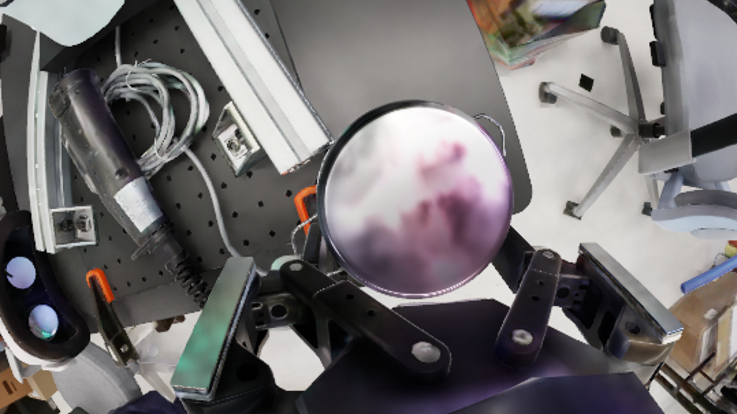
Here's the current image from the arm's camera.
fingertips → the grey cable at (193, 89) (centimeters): 18.6
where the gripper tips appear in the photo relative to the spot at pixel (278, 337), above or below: above
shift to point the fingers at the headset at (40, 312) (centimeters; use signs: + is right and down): [-41.5, 14.2]
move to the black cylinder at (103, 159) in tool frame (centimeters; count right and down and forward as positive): [-22.8, -3.2, 6.0]
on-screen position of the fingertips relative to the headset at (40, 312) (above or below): above
